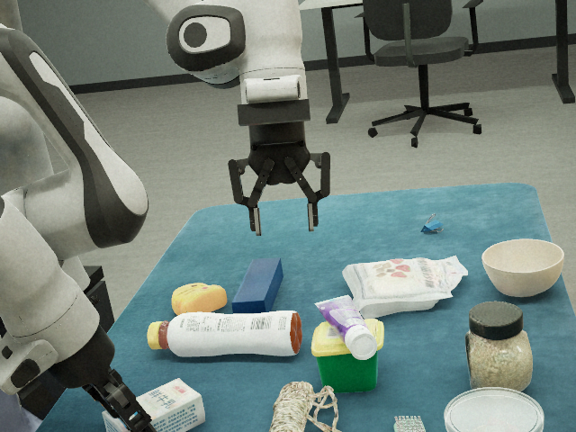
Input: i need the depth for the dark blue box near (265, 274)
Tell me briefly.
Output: Roughly 134.7 centimeters from the viewpoint.
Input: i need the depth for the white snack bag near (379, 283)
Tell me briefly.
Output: Roughly 124.6 centimeters from the viewpoint.
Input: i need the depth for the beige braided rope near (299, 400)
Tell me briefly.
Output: Roughly 100.1 centimeters from the viewpoint.
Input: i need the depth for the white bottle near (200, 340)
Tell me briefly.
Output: Roughly 116.8 centimeters from the viewpoint.
